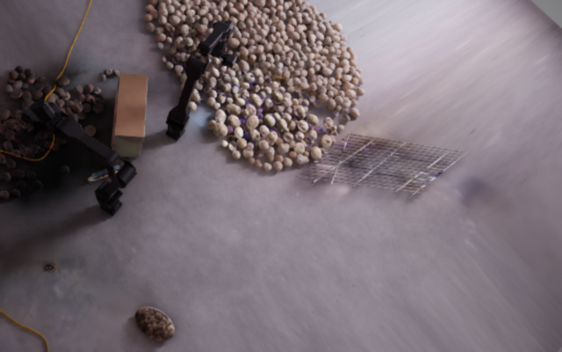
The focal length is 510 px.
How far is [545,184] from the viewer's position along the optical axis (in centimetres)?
284.1

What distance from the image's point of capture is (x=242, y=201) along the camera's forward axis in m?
2.318

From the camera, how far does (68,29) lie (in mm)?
2501

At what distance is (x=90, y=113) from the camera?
2323mm

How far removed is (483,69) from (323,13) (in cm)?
105.3

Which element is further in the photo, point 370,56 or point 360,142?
point 370,56

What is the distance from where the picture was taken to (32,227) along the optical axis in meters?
2.030

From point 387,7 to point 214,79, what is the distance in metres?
1.321

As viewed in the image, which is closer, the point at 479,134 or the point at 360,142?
the point at 360,142

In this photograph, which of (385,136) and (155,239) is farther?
(385,136)

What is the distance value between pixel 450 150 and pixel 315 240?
952 millimetres

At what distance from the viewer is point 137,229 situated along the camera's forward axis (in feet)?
7.002

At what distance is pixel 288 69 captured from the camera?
269.5 cm

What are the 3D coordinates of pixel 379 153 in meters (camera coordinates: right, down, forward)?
(0.509, -0.115, 2.642)

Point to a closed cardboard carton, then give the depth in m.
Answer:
(134,96), 2.216 m

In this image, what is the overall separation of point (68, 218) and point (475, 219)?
1.924 meters

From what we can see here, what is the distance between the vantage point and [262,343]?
2051 millimetres

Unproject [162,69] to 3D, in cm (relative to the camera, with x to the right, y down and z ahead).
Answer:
(-58.4, -52.3, 253.5)
